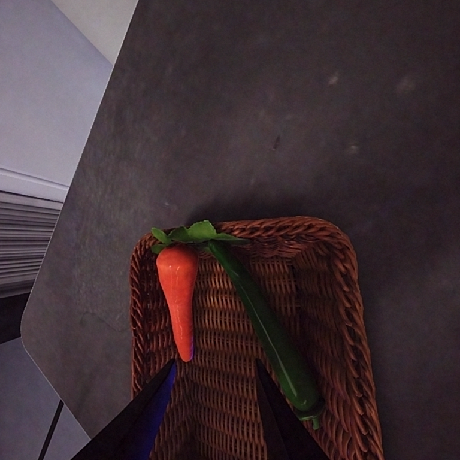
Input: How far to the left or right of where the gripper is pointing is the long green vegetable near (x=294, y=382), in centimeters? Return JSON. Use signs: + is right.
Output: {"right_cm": 6.2}
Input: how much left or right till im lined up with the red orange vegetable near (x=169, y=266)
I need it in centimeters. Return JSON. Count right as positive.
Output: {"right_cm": -4.1}
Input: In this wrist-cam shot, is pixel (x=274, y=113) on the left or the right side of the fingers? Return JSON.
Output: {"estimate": "right"}
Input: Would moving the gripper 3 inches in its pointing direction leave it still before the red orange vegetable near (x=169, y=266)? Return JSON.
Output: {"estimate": false}
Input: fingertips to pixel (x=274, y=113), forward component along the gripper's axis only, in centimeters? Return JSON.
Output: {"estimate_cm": 11.2}
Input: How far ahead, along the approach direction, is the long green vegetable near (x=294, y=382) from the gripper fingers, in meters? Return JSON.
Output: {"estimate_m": 0.011}
